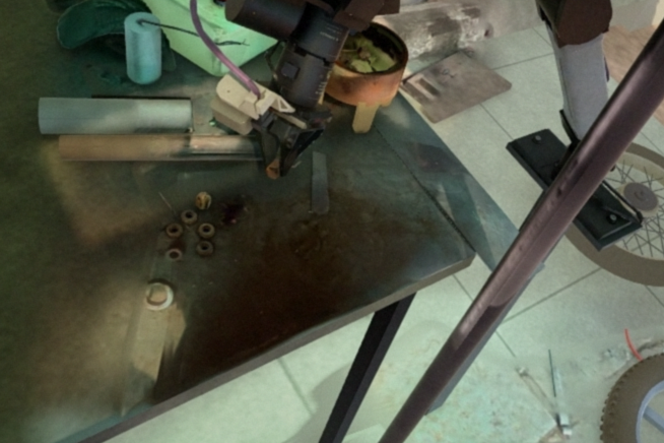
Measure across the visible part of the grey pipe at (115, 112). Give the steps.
Actual size ≈ 4.7 cm
Endpoints: (115, 98), (115, 133)
Size in pixels = 133 - 98 = 35 px
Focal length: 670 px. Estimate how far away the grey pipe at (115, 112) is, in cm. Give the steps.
Distance from the camera = focal length * actual size / size in pixels = 670 * 4.7 / 35 = 90.0 cm
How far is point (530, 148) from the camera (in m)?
1.081
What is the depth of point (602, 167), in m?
0.667
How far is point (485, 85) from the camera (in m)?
2.556
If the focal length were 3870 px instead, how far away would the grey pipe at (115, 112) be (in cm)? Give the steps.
Distance from the camera = focal length * actual size / size in pixels = 3870 * 4.7 / 35 = 519.7 cm
